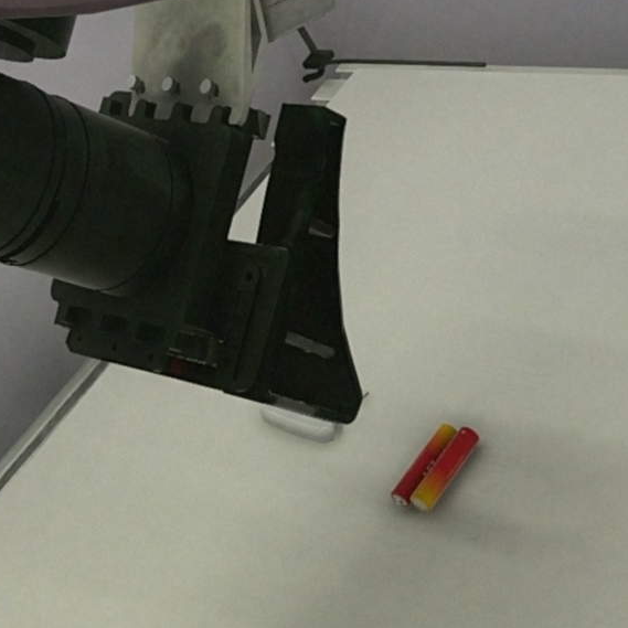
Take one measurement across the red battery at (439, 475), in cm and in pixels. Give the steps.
True size ~ 4.4 cm
Opposite edges: (417, 507), (473, 429)
Apparent size = sqrt((473 - 417)**2 + (507 - 429)**2) = 96 px
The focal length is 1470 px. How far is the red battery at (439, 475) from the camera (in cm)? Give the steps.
Distance from the camera = focal length * true size / apparent size = 1470 * 4.4 / 96 = 67.4 cm
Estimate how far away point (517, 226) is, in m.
0.765
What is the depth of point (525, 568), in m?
0.606
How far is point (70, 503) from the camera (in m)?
0.767
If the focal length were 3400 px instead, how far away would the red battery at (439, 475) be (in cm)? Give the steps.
Distance from the camera = focal length * true size / apparent size = 3400 * 4.4 / 96 = 155.8 cm
